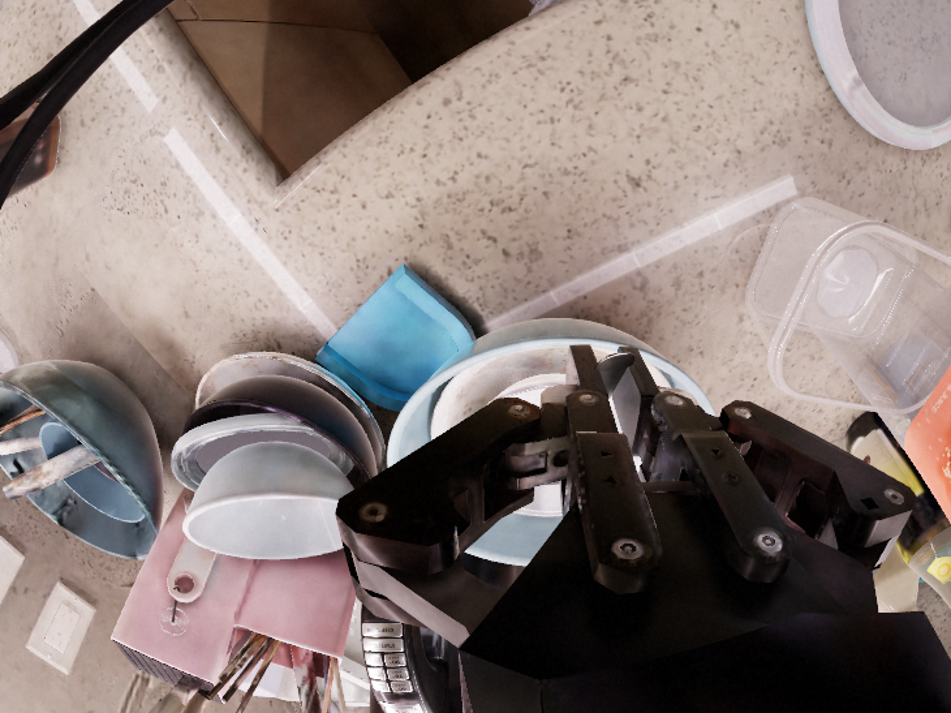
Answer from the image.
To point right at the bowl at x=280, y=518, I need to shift 0.235 m to the left and 0.214 m down.
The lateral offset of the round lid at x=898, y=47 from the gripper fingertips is 0.224 m to the right.
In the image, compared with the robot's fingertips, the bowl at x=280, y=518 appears lower.
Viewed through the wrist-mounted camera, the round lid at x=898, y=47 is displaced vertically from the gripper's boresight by 0.181 m up.
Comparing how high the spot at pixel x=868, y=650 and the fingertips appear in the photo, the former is lower.
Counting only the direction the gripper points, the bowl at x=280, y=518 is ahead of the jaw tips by 0.134 m.
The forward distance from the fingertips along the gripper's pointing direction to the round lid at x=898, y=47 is 0.117 m.
